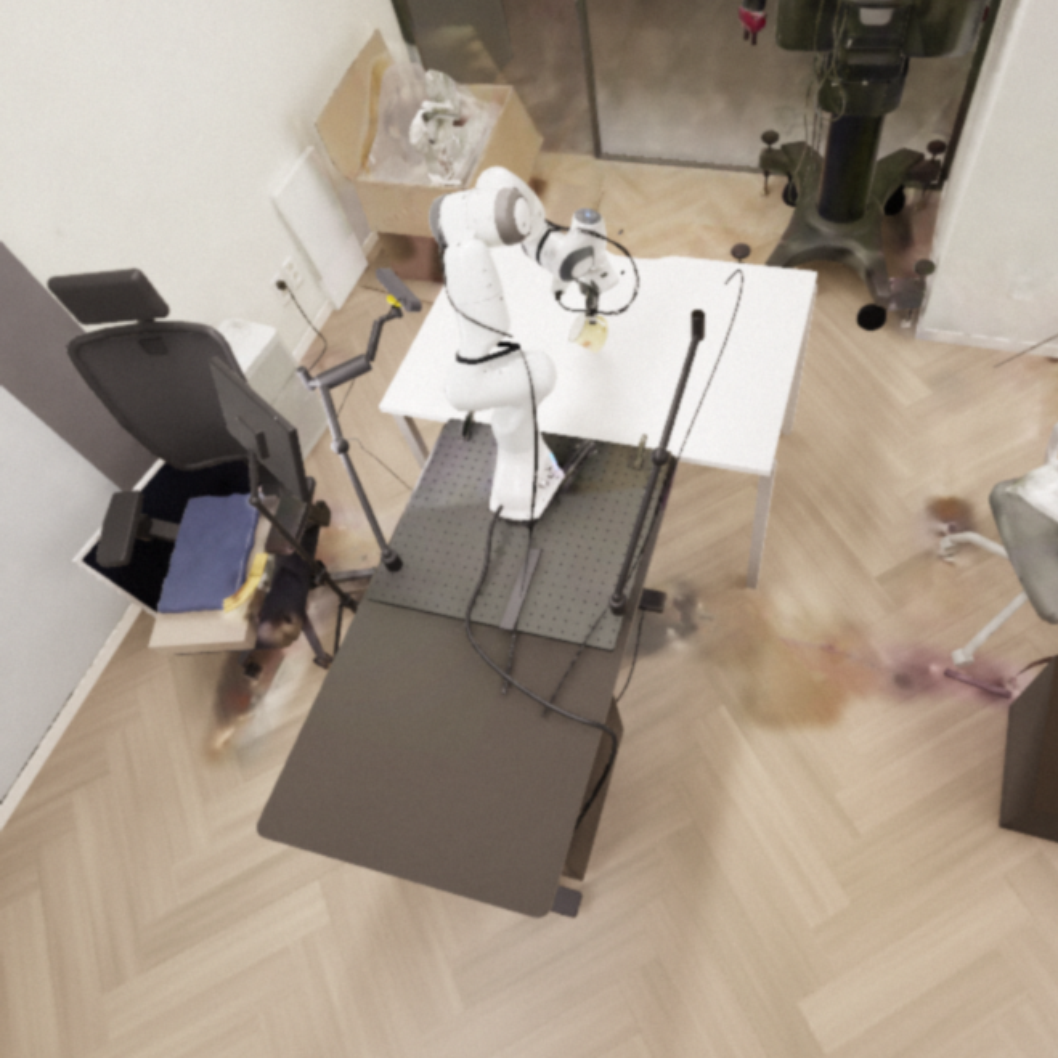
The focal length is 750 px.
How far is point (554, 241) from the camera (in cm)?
187.1
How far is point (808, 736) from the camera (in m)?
2.445
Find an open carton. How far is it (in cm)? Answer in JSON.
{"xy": [379, 129], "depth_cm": 316.7}
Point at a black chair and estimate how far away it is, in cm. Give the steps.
Position in the image: (190, 432)
Endpoints: (82, 272), (238, 460)
Size in pixels = sqrt((238 - 82)^2 + (460 - 272)^2) = 244 px
Real size: about 71.8 cm
Depth = focal length * real size / size in pixels = 750 * 71.8 / 244 = 220.7 cm
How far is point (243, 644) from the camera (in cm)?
224.2
